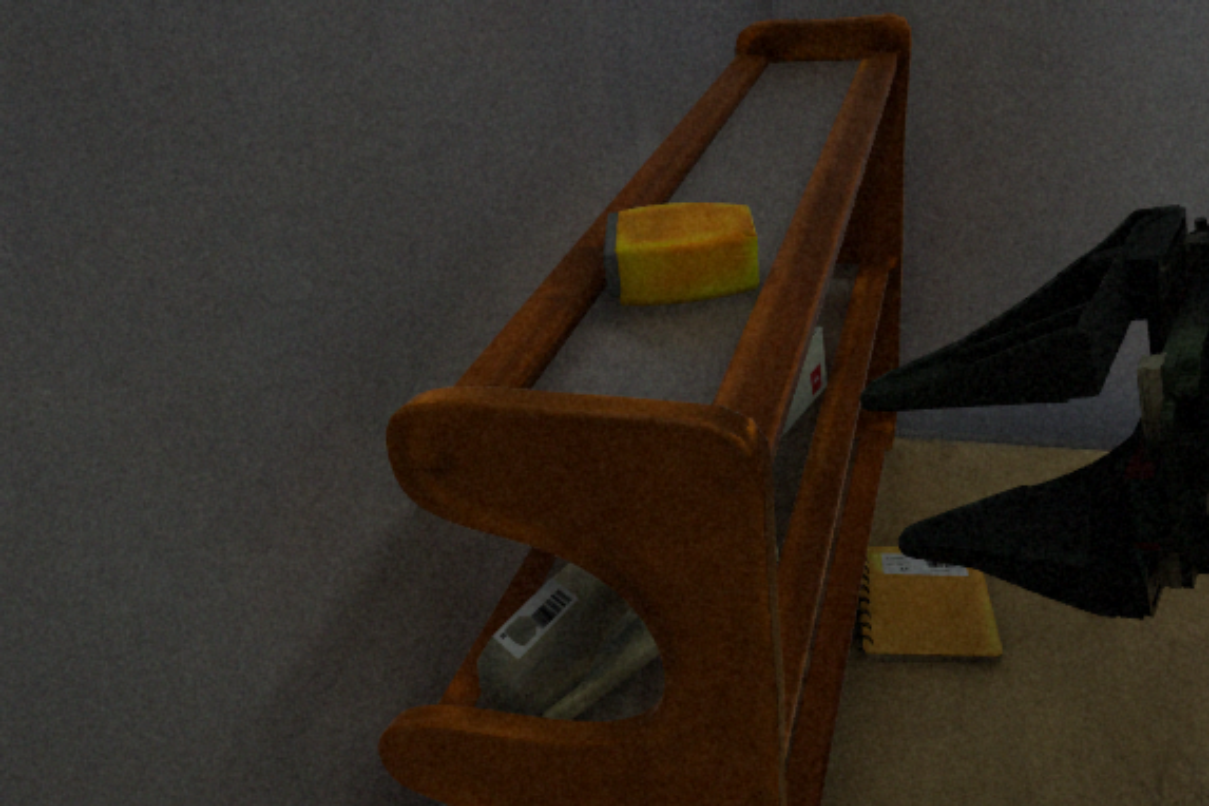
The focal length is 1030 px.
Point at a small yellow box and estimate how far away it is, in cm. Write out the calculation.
Location: (726, 245)
Opposite edges: (603, 258), (757, 248)
Apparent span = sqrt((757 - 603)**2 + (258 - 248)**2) = 154 px
True span ~ 5.4 cm
Distance = focal length * true span / apparent span = 1030 * 5.4 / 154 = 36.1 cm
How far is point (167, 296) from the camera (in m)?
0.334
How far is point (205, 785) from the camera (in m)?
0.368
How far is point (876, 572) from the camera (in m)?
0.674
